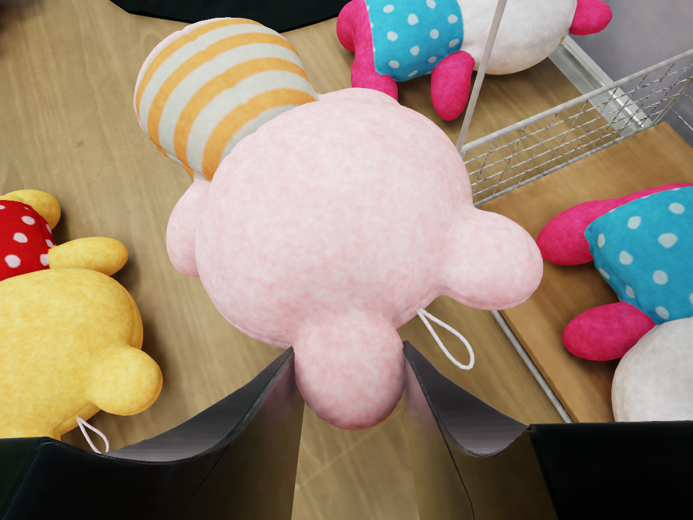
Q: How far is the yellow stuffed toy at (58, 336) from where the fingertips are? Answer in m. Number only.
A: 0.168
